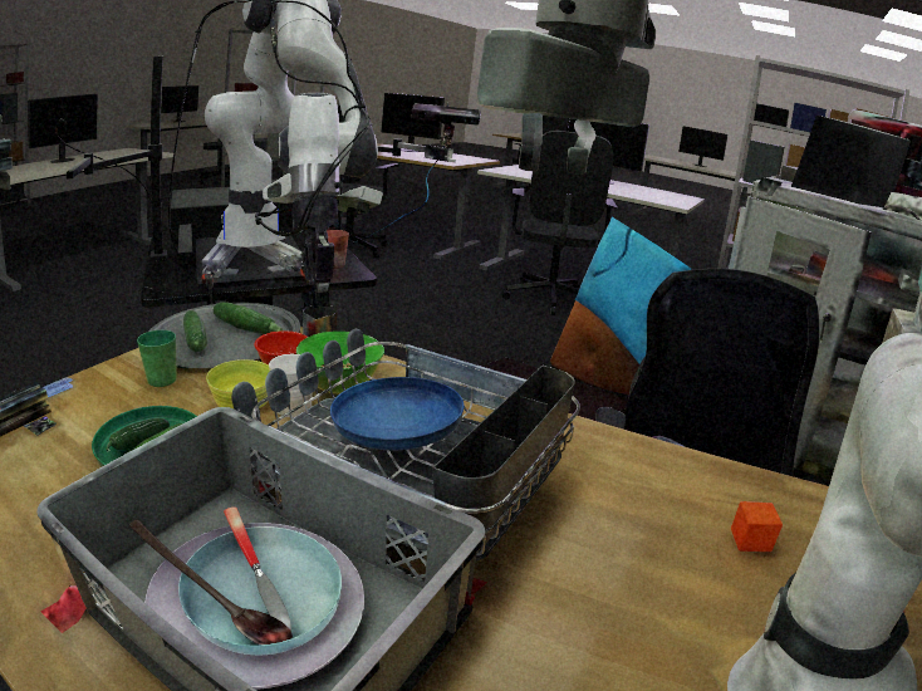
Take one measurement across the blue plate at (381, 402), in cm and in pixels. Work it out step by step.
Physical size ≈ 18.6 cm
Edges: (330, 413), (463, 413)
Size in the image = 463 - 330 = 133 px
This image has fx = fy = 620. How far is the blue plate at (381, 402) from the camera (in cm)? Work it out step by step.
Distance from the camera = focal length × physical size / size in the image = 620 × 18.6 / 133 = 86.7 cm
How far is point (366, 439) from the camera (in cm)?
73.6
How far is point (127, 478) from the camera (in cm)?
56.4
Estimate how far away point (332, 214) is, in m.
0.934
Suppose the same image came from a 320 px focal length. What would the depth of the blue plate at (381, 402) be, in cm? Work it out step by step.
Distance from the camera = focal length × physical size / size in the image = 320 × 18.6 / 133 = 44.8 cm
